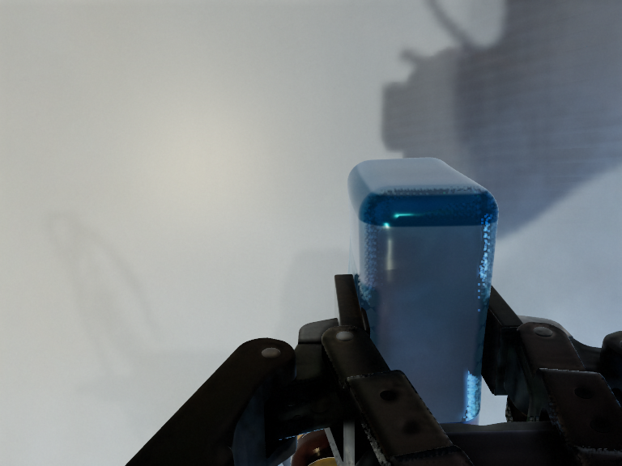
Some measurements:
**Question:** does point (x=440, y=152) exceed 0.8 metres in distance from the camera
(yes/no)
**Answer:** No.

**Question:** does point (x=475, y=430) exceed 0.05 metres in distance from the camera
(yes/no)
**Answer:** Yes.

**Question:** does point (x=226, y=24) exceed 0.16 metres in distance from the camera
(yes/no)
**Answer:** Yes.

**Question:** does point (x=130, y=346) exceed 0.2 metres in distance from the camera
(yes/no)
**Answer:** Yes.

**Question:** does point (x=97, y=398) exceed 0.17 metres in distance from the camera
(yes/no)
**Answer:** Yes.

